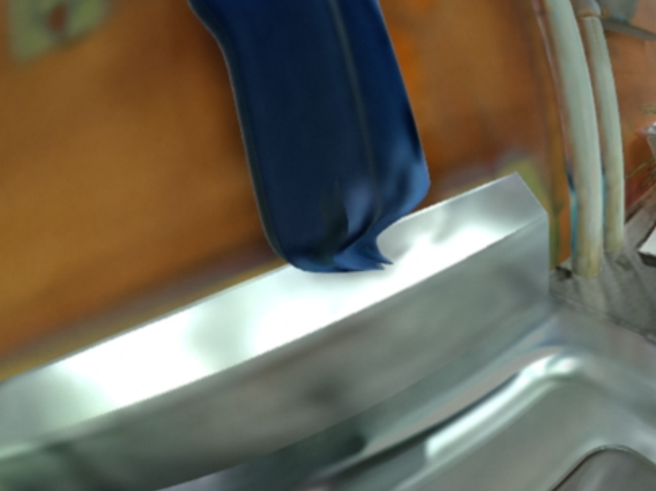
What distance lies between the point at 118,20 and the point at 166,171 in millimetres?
85

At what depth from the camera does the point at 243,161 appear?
0.16 m

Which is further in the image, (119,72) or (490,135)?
(490,135)

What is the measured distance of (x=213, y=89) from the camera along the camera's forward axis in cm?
14.9

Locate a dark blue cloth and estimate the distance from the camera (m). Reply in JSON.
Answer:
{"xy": [309, 193], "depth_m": 0.128}

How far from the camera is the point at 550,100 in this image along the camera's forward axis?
0.736 feet

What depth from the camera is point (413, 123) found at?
131 mm

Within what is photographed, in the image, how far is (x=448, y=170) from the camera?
0.668ft

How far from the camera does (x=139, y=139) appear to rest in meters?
0.14

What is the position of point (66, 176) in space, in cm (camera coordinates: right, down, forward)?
(-12.9, -3.4, 13.2)

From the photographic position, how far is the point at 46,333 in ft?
0.47

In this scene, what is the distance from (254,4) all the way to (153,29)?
0.07 metres

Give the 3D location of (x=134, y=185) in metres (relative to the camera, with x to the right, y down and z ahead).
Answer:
(-0.094, -0.029, 0.146)

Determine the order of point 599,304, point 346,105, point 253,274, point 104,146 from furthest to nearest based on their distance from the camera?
point 599,304, point 253,274, point 104,146, point 346,105

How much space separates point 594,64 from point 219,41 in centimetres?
28.9

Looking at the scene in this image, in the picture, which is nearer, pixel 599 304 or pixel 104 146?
pixel 104 146

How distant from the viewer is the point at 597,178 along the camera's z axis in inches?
8.02

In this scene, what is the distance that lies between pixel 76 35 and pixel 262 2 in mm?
103
